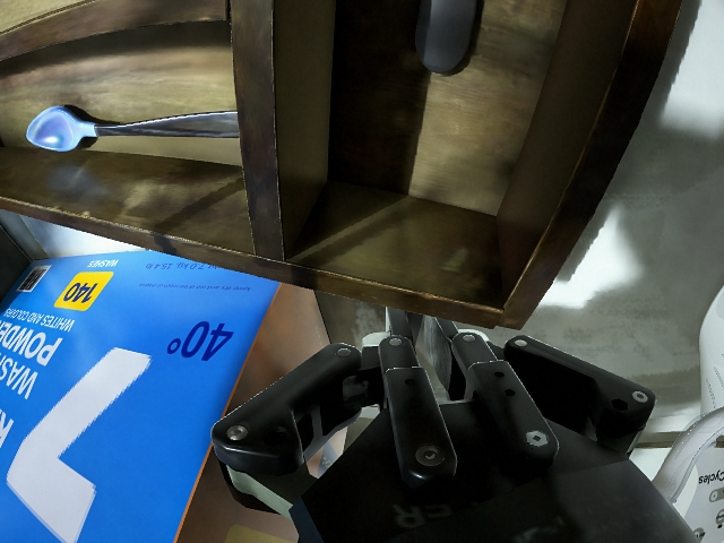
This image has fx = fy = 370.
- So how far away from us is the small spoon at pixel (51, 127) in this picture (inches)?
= 4.8
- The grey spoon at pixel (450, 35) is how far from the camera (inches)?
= 3.1
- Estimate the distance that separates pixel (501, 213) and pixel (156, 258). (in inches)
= 6.6
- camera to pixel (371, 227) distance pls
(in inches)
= 4.3
